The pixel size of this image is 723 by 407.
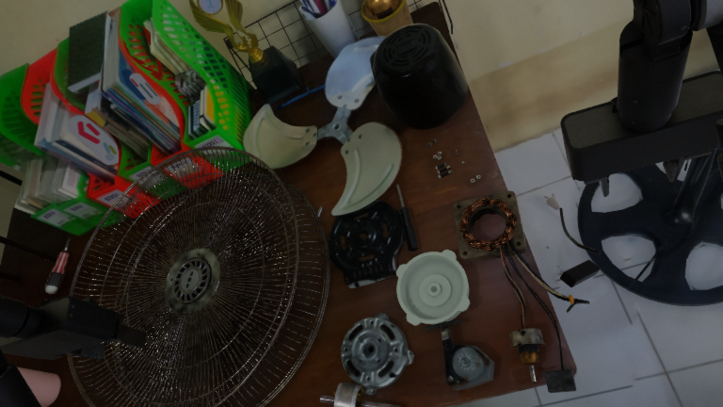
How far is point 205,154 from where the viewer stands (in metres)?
0.999

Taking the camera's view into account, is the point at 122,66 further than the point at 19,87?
No

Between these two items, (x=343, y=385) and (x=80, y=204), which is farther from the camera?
(x=80, y=204)

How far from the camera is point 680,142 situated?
0.469 meters

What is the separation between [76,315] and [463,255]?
1.750ft

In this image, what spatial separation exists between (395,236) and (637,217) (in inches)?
34.49

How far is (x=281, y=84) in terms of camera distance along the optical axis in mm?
1052

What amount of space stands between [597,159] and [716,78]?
121mm

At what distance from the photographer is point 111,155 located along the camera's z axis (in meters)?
1.043

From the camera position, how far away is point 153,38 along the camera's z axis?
94.6cm

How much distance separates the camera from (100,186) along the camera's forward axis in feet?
3.390

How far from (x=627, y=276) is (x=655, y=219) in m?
0.180

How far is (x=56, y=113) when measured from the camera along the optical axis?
94.5cm

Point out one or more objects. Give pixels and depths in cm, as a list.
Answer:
- copper wound square stator [468,248]: 72.3 cm
- books [120,85]: 83.5 cm
- green file holder [163,12]: 89.4 cm
- black motor cover [409,77]: 77.3 cm
- metal fan guard [188,253]: 89.0 cm

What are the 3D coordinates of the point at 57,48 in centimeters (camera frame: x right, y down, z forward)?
(-58.9, -30.0, 93.4)

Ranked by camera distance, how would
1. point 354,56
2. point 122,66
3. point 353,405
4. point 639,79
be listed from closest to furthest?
point 639,79 → point 353,405 → point 122,66 → point 354,56

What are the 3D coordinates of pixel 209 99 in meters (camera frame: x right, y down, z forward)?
(-0.299, -0.204, 0.946)

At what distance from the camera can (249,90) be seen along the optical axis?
111.7 cm
